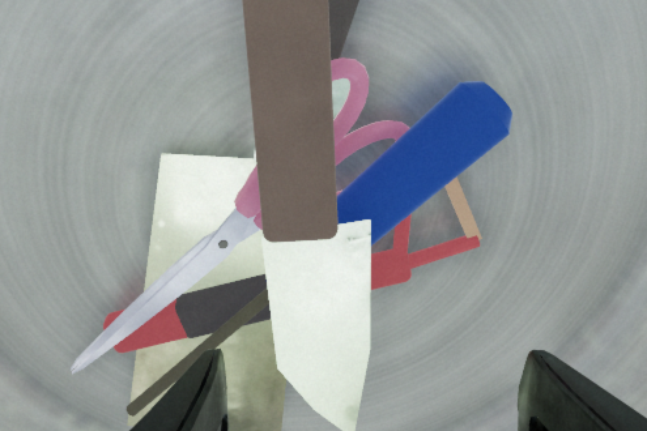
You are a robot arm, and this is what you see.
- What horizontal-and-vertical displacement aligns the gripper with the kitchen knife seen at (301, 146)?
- 15 millimetres to the left, 9 millimetres up
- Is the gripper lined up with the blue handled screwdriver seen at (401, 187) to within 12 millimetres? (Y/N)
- N
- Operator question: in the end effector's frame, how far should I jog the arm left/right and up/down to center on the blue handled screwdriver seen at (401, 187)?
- 23 millimetres to the right, 14 millimetres down
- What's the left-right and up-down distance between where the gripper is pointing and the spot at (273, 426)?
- 33 millimetres to the left, 175 millimetres down
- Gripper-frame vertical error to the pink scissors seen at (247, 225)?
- 37 millimetres down
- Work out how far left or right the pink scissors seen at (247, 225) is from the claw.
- 39 millimetres to the left
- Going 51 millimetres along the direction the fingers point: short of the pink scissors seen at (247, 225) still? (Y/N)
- Y
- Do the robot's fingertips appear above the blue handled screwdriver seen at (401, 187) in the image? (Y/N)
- N
